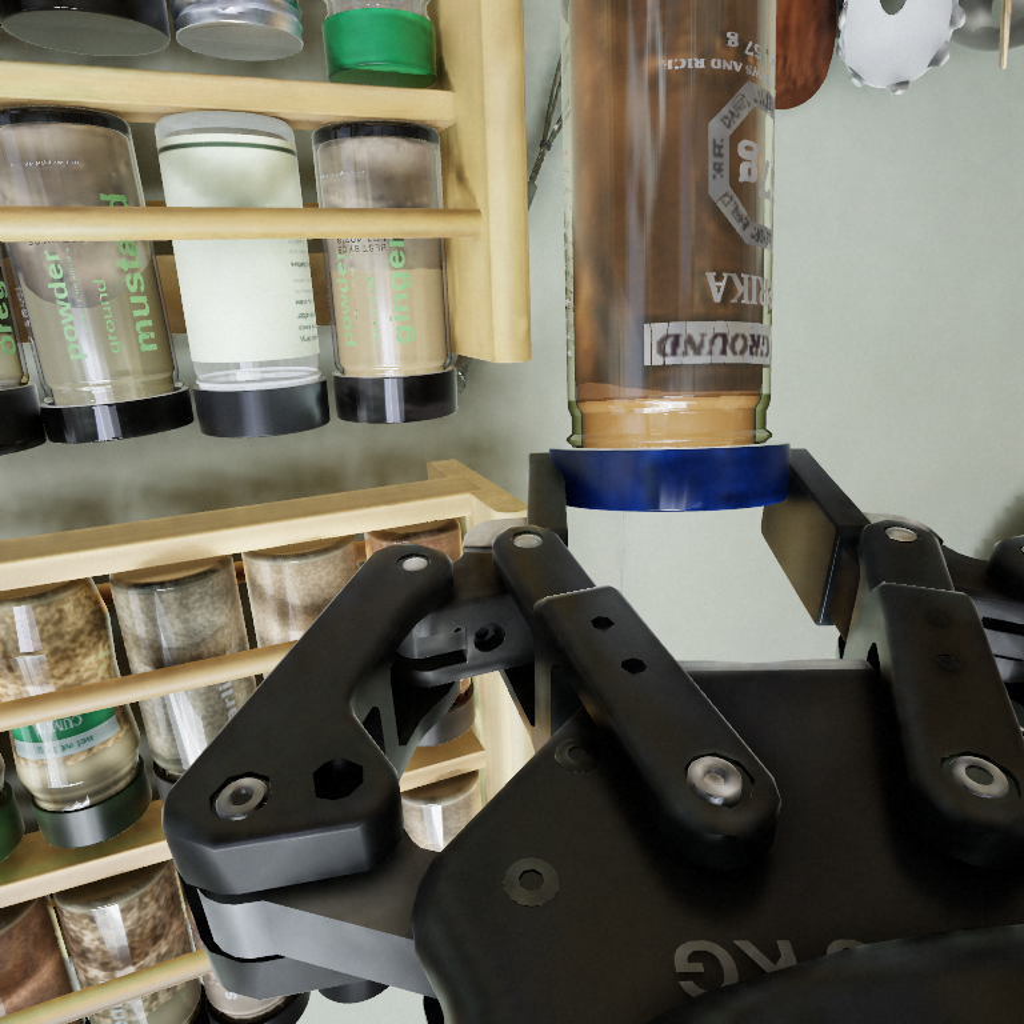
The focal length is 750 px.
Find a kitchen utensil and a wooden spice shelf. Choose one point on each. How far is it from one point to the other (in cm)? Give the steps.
Kitchen utensil: pixel (887, 46), depth ≈ 39.1 cm
Wooden spice shelf: pixel (62, 562), depth ≈ 27.0 cm
Offset in the image plane ≈ 44.5 cm
Depth offset = 39.1 − 27.0 = 12.1 cm
Total distance = √(offset in the image plane² + depth offset²) = √(44.5² + 12.1²) = 46.1 cm
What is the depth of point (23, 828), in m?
0.307
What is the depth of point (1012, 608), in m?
0.115
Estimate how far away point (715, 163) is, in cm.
13.4
